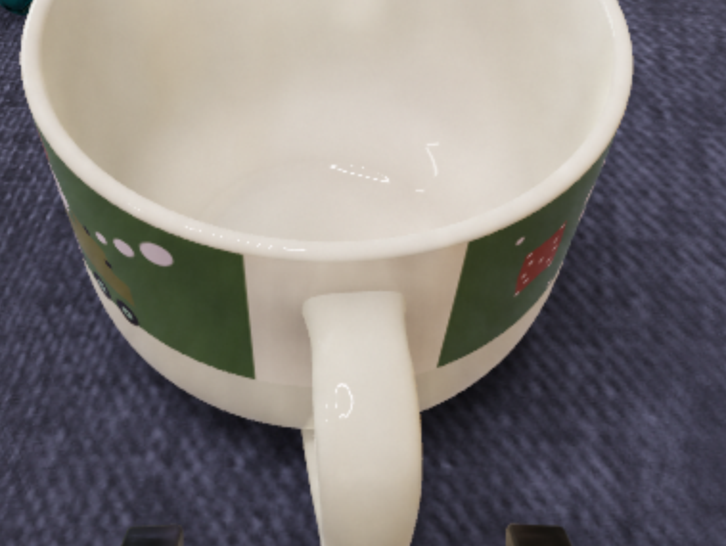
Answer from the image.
Looking through the camera, the mug at (445, 136) is about 26.2 cm away.
Looking through the camera, the spot at pixel (62, 361) is about 23.8 cm away.
Looking through the camera, the spot at pixel (393, 163) is about 26.9 cm away.
Looking through the camera, the spot at pixel (525, 204) is about 15.9 cm away.
Looking through the camera, the spot at pixel (87, 493) is about 21.7 cm away.
